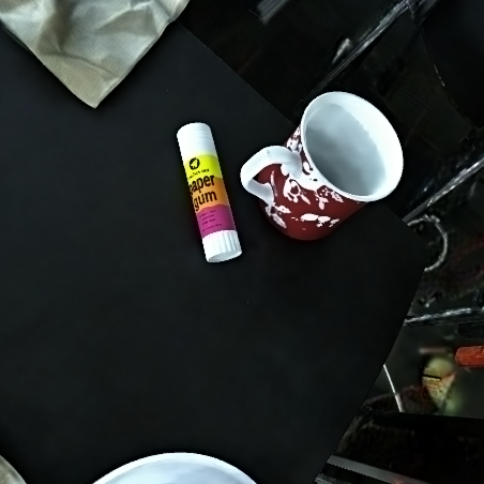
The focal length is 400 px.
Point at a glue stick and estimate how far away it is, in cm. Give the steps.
Pixel: (201, 176)
Opposite edges: (199, 155), (225, 260)
Size in the image = √((225 - 199)² + (260 - 155)²) = 108 px
True size ≈ 9.0 cm
Distance = focal length · true size / size in the image = 400 · 9.0 / 108 = 33.3 cm
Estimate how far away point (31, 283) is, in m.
0.293
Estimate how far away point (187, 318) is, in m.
0.329
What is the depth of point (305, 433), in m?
0.343
